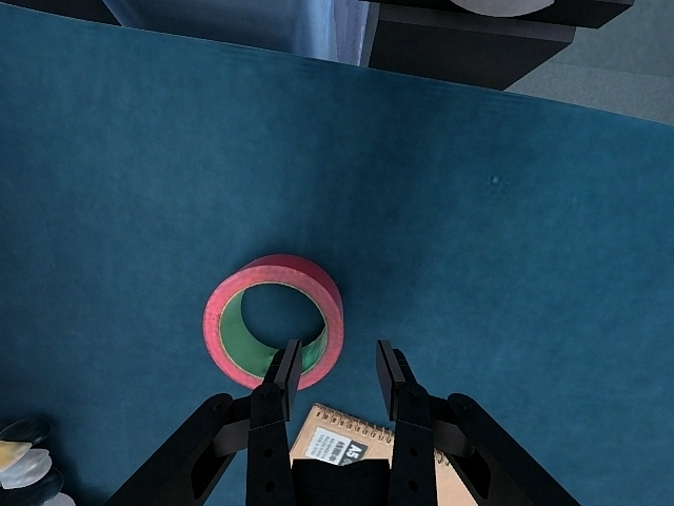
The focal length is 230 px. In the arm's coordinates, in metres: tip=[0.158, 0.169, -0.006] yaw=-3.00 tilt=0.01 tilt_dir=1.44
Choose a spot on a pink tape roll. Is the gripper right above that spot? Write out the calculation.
Pink tape roll: pixel (228, 353)
Going straight down, the gripper lands at: (338, 332)
Error right in the image ~ -0.083 m
Error up in the image ~ -0.017 m
Image right, in the arm's axes = (cos(yaw), sin(yaw)) = (cos(-3.00), sin(-3.00)) = (-0.990, -0.141)
Image up, in the arm's axes = (-sin(yaw), cos(yaw)) = (0.141, -0.990)
Move = error right * image right + error up * image up = -0.083 * (-0.990, -0.141) + (-0.017) * (0.141, -0.990) = (0.080, 0.029) m
New position = tip + move = (0.158, 0.169) + (0.080, 0.029) = (0.238, 0.198) m
Length of the move = sqrt(0.080**2 + 0.029**2) = 0.085 m
Lined up (within 0.02 m)? 0.085 >= 0.02, so no
